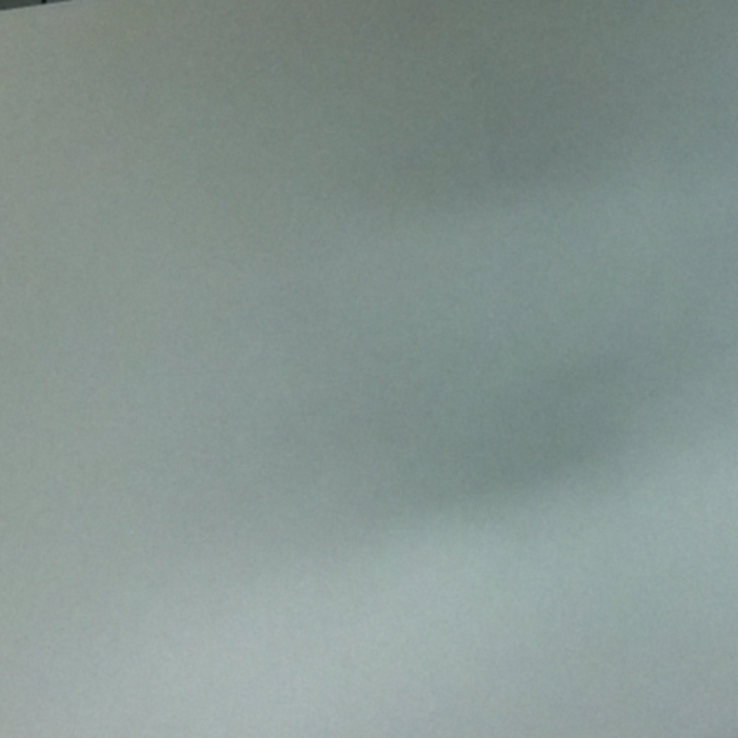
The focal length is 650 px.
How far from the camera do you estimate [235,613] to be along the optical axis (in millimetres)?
381

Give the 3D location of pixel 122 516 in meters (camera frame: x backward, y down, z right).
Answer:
(-0.392, 0.087, -0.126)

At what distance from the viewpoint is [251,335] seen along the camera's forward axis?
1.341 feet

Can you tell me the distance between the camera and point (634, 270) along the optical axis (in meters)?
0.414

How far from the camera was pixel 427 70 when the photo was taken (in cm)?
43.5

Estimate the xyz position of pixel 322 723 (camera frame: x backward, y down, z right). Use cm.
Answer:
(-36.8, 21.0, -2.7)

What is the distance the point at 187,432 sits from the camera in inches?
15.73

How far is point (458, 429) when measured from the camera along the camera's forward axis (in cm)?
39.7

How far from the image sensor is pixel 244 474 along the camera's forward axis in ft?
1.295

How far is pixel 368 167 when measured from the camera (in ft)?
1.395

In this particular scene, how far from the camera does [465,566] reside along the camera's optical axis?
38.2cm

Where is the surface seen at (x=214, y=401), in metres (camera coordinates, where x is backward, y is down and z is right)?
(-0.402, 0.026, -0.078)
